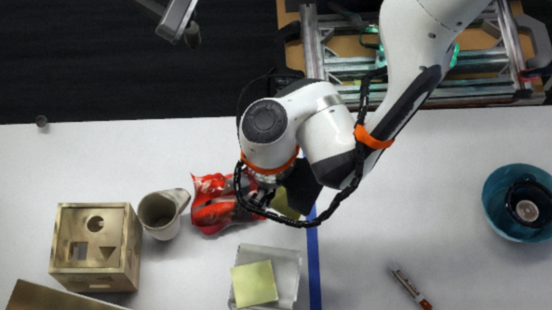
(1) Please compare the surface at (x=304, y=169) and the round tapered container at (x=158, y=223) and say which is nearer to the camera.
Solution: the surface at (x=304, y=169)
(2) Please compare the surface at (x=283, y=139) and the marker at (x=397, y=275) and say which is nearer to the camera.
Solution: the surface at (x=283, y=139)
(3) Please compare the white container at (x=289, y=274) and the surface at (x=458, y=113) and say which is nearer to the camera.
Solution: the white container at (x=289, y=274)
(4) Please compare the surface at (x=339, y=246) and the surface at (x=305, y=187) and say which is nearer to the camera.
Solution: the surface at (x=305, y=187)
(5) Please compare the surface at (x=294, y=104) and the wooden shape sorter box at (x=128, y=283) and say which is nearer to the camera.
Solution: the surface at (x=294, y=104)
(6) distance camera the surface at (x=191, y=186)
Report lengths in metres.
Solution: 1.42 m
